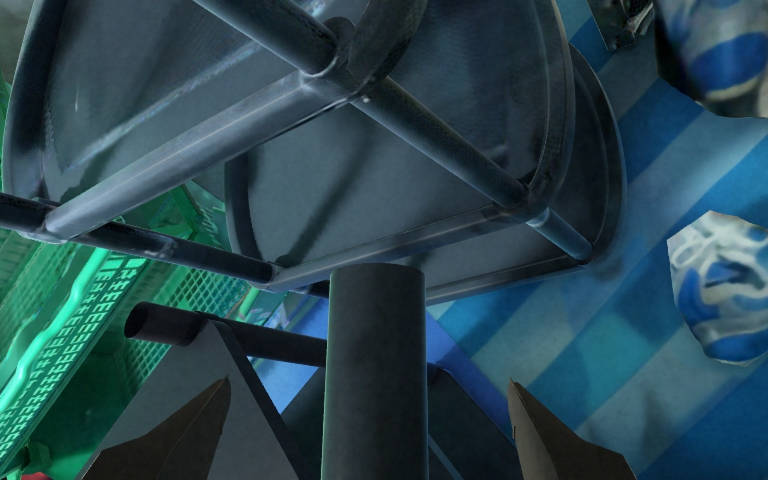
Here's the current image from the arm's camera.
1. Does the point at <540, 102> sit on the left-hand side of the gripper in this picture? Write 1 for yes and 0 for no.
0
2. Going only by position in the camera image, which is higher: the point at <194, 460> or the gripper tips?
In the camera image, the gripper tips appear higher than the point at <194, 460>.
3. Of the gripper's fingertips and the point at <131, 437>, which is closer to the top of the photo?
The gripper's fingertips are closer to the top edge than the point at <131, 437>.
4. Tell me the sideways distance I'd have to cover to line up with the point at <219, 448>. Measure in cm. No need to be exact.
Measured left/right from the fingertips, the point at <219, 448> sits 11 cm left.
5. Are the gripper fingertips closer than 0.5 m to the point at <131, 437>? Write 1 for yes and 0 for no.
1
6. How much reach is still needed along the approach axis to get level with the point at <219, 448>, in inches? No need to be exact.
Along the tool axis, the point at <219, 448> sits beyond the tool tip by 8 in.
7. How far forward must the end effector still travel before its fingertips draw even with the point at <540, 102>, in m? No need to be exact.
Along the gripper's pointing direction, the point at <540, 102> lies ahead of the fingertips by 0.39 m.
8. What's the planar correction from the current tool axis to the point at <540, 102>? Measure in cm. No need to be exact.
Aligning the claw with the point at <540, 102> in the gripper's own frame takes 14 cm right and 4 cm up.
